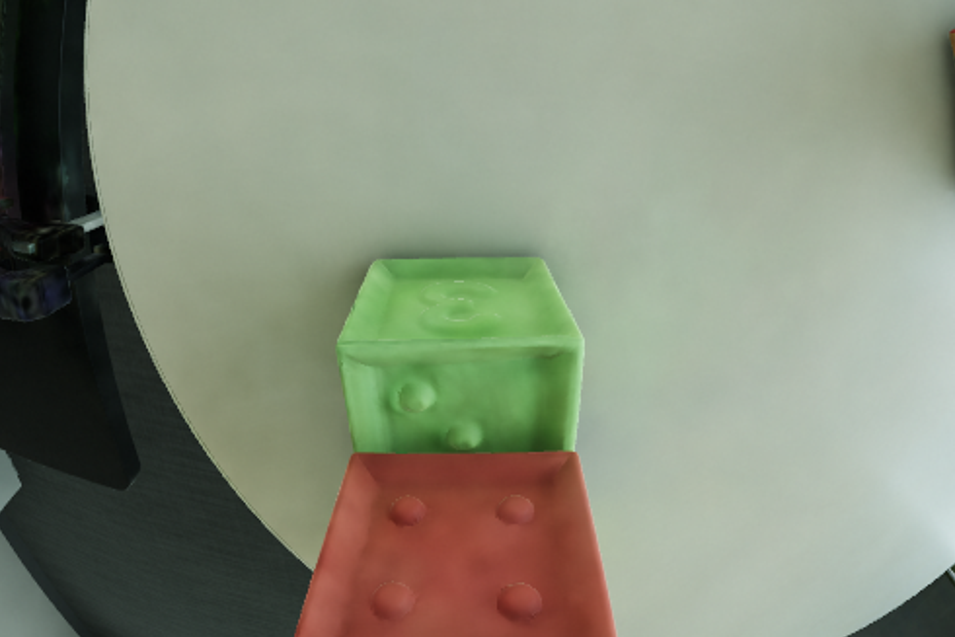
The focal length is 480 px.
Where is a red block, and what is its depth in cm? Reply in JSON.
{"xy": [509, 600], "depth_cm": 7.4}
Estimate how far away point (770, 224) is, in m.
0.14
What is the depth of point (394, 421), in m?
0.11
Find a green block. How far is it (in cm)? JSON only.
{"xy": [447, 324], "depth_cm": 11.4}
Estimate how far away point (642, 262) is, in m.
0.15
